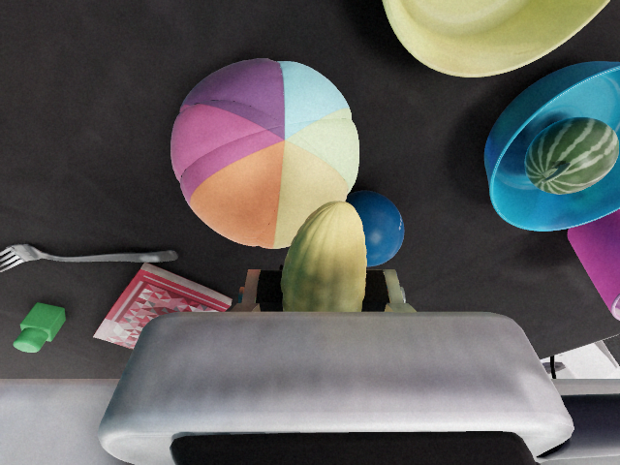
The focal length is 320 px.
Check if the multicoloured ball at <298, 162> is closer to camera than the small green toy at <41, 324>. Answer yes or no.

Yes.

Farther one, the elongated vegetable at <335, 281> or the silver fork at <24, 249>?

The silver fork.

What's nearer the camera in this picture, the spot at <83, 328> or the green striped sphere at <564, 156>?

The green striped sphere at <564, 156>.

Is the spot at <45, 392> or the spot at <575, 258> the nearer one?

The spot at <45, 392>.

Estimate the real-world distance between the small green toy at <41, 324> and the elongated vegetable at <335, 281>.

~432 millimetres.

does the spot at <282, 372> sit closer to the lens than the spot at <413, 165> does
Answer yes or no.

Yes.

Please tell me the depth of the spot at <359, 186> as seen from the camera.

~279 millimetres.

